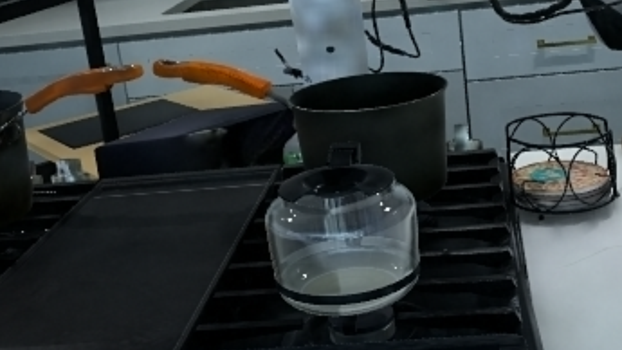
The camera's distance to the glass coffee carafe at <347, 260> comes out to 0.76 m.
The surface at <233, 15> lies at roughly 2.61 m from the camera.
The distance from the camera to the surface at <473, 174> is 1.11 m.
